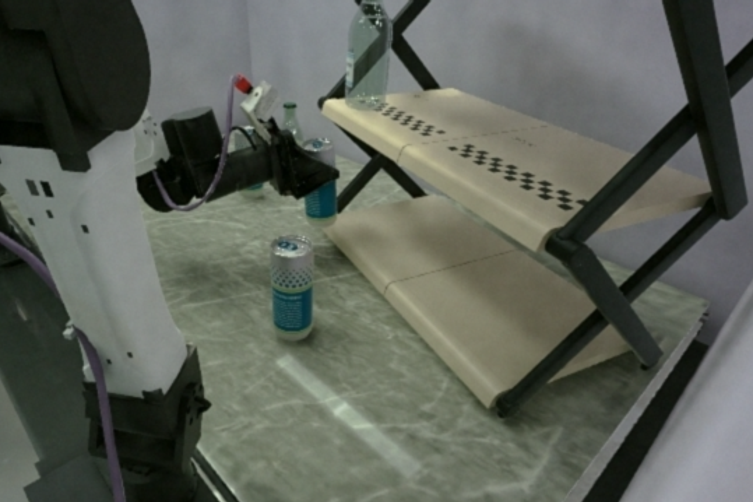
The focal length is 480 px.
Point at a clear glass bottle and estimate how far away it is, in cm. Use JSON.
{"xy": [359, 74], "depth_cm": 67.6}
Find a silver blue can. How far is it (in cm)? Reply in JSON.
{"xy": [320, 207], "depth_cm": 76.1}
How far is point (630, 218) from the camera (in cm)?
45.1
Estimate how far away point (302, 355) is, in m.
0.61
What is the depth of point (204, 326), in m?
0.65
